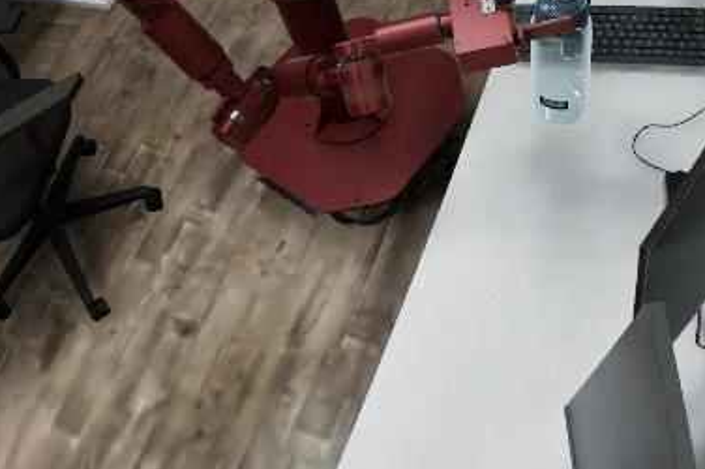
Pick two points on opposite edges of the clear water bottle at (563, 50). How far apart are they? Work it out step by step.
True size ≈ 8.2 cm
Opposite edges: (530, 50), (590, 50)
Size in pixels = 590 - 530 = 60 px
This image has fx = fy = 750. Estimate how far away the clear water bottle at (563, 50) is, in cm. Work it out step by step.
Depth = focal length * true size / size in pixels = 750 * 8.2 / 60 = 102.5 cm
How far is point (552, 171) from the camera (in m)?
1.14
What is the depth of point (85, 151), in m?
2.38
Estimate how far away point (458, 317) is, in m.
1.05
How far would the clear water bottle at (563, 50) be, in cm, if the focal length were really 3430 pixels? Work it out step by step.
Depth = focal length * true size / size in pixels = 3430 * 8.2 / 60 = 468.8 cm
